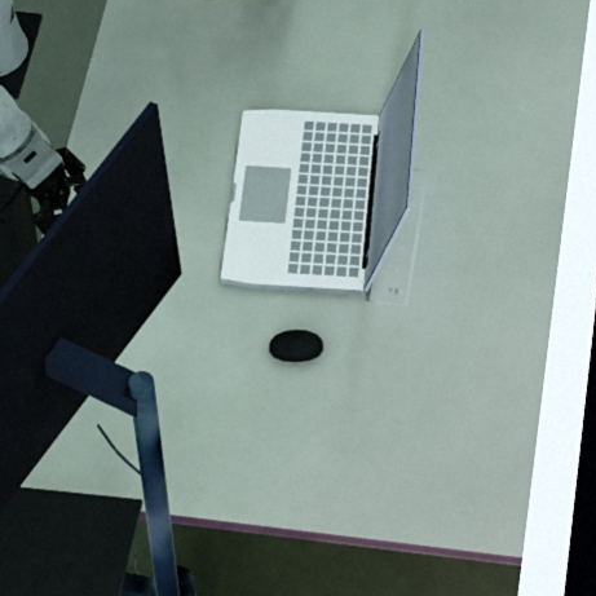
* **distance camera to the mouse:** 4.25 m.
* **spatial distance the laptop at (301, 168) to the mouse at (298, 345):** 0.39 m.
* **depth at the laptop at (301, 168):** 4.50 m.
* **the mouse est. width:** 0.05 m.
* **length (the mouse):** 0.09 m.
